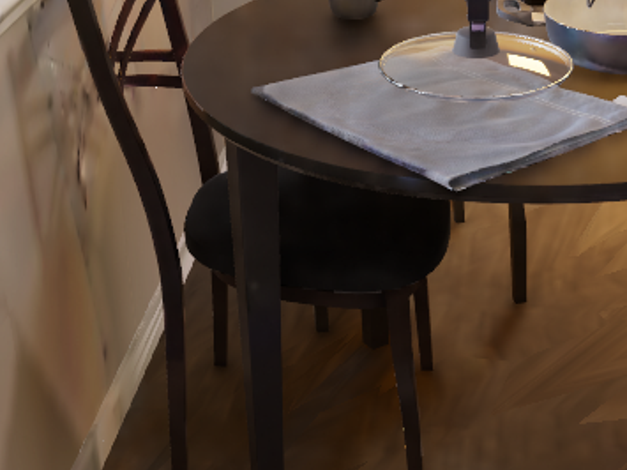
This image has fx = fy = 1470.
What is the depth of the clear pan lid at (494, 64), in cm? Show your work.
Real span ≈ 26.9 cm
Edge pixels: (377, 64), (574, 64)
Span in the image = 574 − 377 = 197 px
Depth = focal length × real span ÷ span in the image = 1470 × 26.9 ÷ 197 = 200.7 cm
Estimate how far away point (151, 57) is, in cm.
251.1
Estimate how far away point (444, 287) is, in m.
3.149
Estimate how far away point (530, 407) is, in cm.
272.3
